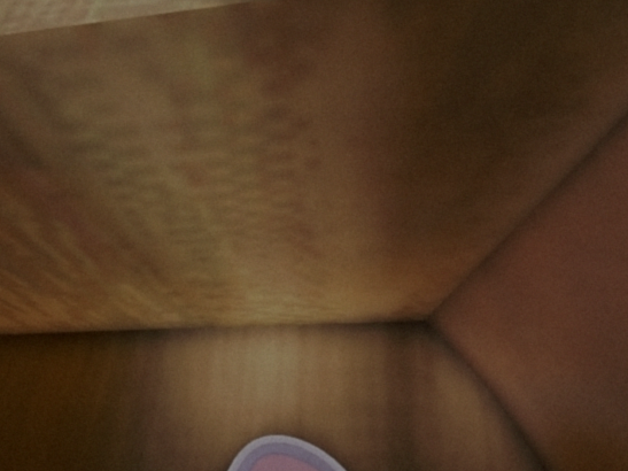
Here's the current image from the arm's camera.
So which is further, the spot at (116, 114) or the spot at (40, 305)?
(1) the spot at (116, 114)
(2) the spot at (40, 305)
(2) the spot at (40, 305)
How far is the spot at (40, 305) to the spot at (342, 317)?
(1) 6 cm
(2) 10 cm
(2) 10 cm
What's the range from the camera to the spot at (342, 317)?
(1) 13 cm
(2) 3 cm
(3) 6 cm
(1) 13 cm
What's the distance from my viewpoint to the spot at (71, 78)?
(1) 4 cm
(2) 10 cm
(1) 4 cm
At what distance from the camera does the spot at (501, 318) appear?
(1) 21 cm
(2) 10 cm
(2) 10 cm
